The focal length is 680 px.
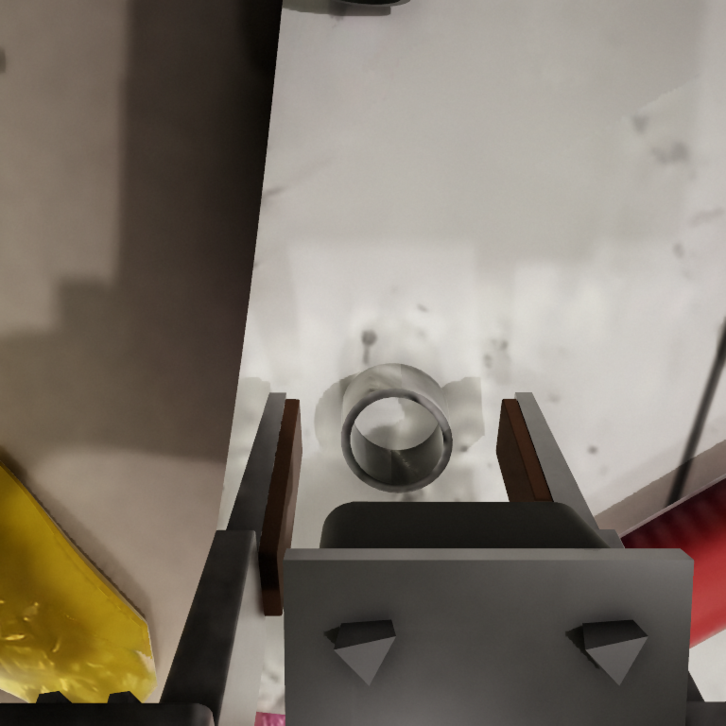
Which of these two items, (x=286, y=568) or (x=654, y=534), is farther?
(x=654, y=534)

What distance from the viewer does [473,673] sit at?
0.046 metres

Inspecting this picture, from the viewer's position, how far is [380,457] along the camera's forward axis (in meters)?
0.168

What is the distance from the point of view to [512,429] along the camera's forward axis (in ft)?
0.456

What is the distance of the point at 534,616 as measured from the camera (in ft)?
0.149

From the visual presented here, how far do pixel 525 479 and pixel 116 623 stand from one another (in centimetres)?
44.5

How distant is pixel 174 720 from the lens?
0.241 ft

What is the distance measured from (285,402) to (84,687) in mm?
463

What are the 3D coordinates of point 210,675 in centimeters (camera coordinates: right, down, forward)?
(-1.9, 3.9, 8.5)

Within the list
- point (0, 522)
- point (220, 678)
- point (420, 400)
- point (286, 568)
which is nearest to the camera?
point (286, 568)

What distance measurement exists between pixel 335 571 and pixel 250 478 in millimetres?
82

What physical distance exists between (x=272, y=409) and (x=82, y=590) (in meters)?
0.404

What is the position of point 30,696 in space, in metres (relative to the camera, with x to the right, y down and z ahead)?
(-0.251, 0.252, 0.516)

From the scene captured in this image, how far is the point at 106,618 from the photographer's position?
48.3 cm

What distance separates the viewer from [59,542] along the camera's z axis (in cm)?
47.8

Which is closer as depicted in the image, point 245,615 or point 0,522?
point 245,615

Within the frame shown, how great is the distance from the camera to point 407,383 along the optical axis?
0.512 feet
